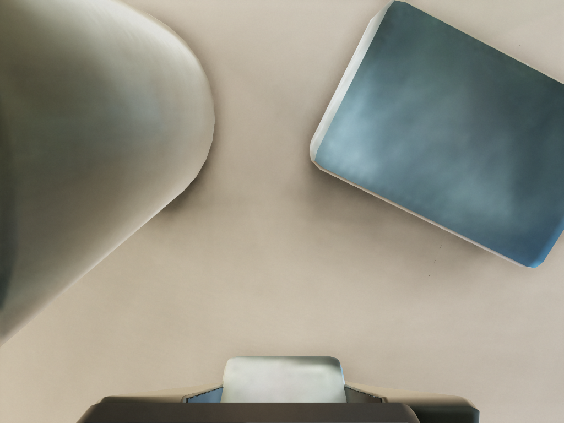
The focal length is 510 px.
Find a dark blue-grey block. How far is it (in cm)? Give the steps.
Location: (457, 133)
Opposite edges: (420, 218), (503, 51)
Size in the image = sqrt((503 - 420)^2 + (218 - 51)^2) = 186 px
Real size: about 5.4 cm
Depth = focal length * real size / size in the image = 510 * 5.4 / 186 = 14.8 cm
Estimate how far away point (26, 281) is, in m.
0.06
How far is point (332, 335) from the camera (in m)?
0.20
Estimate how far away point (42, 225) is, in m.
0.06
